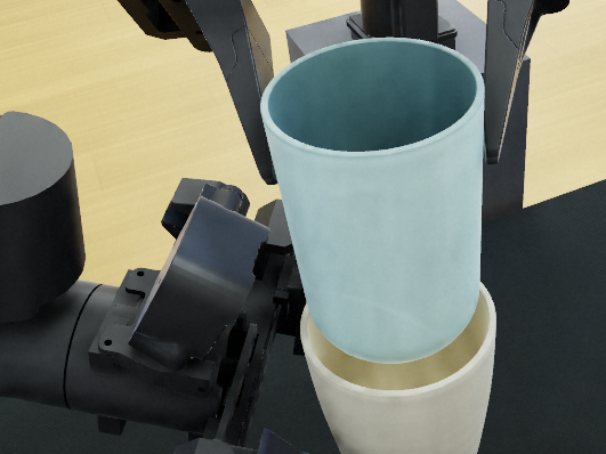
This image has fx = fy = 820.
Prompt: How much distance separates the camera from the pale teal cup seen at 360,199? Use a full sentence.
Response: From the viewpoint of this photo, the pale teal cup seen at 360,199 is 243 millimetres away.

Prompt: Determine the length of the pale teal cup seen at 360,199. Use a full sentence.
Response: The estimated length of the pale teal cup seen at 360,199 is 114 millimetres.

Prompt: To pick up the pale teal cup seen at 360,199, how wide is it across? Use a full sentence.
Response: The true width of the pale teal cup seen at 360,199 is 65 millimetres.

